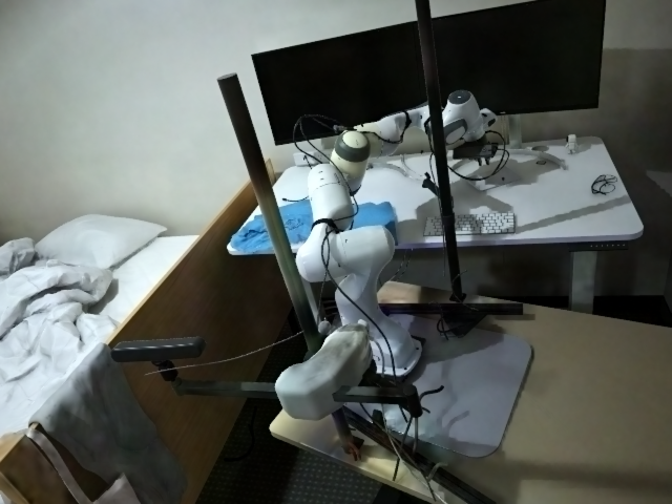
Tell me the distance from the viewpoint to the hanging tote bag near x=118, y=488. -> 1.26 m
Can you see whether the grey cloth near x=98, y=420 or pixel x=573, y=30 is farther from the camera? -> pixel x=573, y=30
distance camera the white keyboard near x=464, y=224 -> 1.57 m
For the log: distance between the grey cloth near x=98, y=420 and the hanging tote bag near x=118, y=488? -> 0.19 m
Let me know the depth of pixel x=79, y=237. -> 2.43 m
